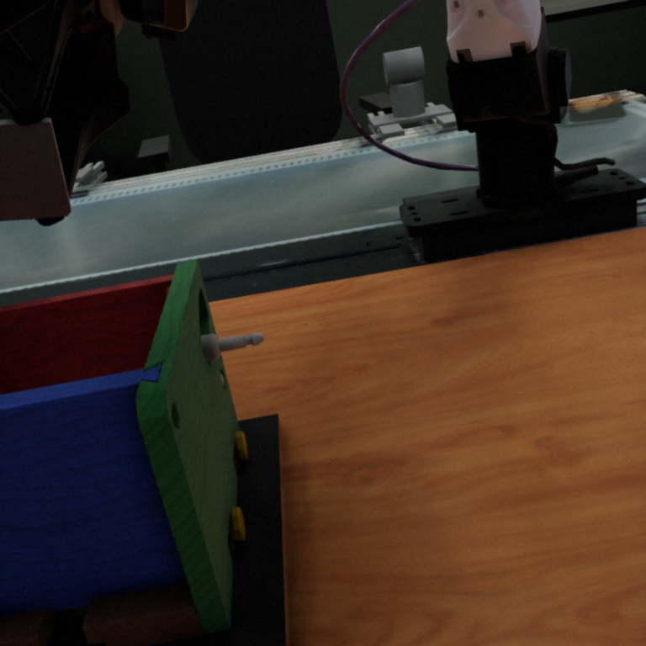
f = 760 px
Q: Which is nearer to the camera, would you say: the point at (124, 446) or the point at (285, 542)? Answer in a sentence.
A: Weighing the point at (124, 446) against the point at (285, 542) for camera distance, the nearer is the point at (124, 446).
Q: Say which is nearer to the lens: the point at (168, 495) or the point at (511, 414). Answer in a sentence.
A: Between the point at (168, 495) and the point at (511, 414), the lens is nearest to the point at (168, 495).
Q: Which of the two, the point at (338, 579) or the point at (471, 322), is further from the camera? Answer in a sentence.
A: Of the point at (338, 579) and the point at (471, 322), the one sitting further away is the point at (471, 322).
